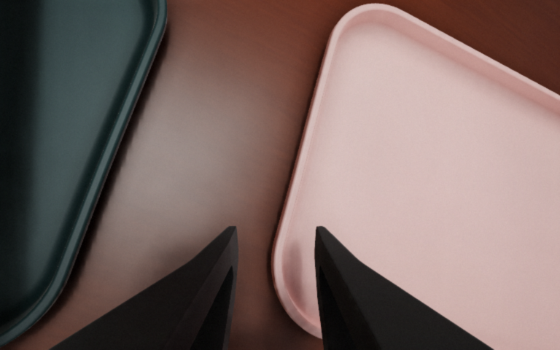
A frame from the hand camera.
Question: How much extra depth does the surface at (x=302, y=11) have over the surface at (x=286, y=310)? Round it.
Answer: 4 cm

Question: Distance to the surface at (x=214, y=17) exceeds distance to the surface at (x=81, y=146) by how much? Round it.
Answer: 3 cm

Question: Looking at this photo, is the surface at (x=392, y=162) or the surface at (x=133, y=211) farther from where the picture was taken?
Answer: The surface at (x=392, y=162)

